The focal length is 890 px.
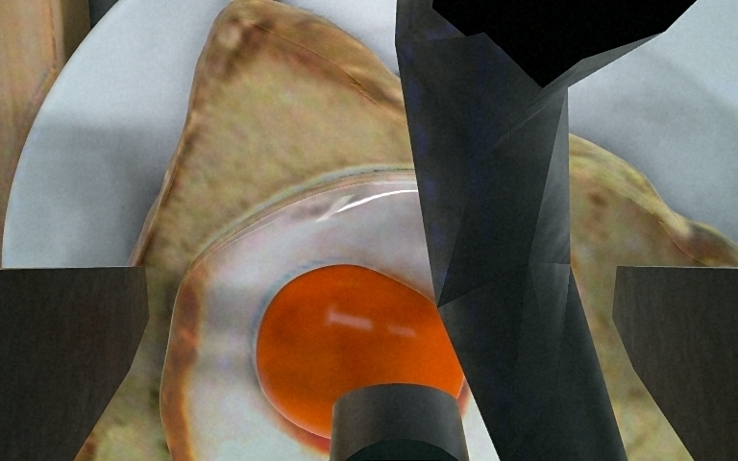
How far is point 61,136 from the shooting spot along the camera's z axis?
17.4cm

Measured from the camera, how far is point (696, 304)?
0.13 meters

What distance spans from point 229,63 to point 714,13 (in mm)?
87

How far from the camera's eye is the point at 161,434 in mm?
191

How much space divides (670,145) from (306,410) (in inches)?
3.68

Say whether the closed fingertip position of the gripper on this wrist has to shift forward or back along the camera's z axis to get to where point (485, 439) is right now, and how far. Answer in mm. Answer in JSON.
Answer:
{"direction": "forward", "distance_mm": 23}

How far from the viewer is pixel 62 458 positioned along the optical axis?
0.13m

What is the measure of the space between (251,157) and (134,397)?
6.2 cm

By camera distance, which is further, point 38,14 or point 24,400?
point 38,14

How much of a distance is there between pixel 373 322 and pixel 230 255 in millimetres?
29

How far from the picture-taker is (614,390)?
18.5 centimetres

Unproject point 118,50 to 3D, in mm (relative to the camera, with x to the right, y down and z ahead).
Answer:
(-47, -34, 166)

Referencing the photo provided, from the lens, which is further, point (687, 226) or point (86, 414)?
point (687, 226)

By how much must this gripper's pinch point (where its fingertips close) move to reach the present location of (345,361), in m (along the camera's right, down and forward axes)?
(-0.006, 0.014, 0.000)

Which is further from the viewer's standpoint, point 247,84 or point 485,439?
point 485,439

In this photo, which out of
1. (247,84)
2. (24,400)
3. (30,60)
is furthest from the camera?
(30,60)

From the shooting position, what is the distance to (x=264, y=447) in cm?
18.3

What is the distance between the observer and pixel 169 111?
175 mm

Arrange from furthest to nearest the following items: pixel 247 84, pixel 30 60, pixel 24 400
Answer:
pixel 30 60, pixel 247 84, pixel 24 400

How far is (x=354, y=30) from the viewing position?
16.7cm

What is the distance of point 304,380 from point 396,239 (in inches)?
1.24

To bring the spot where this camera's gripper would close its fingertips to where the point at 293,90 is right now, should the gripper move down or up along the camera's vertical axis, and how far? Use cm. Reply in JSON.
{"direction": "up", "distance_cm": 3.3}

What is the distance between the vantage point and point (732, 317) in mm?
118

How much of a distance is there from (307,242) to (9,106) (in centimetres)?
7.0

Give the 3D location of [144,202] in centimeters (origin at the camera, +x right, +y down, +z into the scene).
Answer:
(-4.7, -0.6, 18.6)

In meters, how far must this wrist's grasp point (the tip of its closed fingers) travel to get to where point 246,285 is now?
0.03

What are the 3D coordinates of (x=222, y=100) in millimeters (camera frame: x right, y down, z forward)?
(-25, -22, 152)
